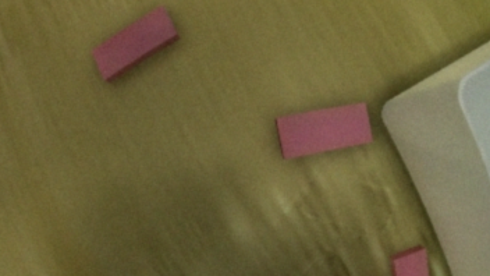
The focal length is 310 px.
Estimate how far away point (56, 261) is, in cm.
15.4
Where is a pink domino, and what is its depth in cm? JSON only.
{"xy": [330, 135], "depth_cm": 14.7}
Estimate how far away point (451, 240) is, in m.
0.14
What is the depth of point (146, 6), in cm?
14.6
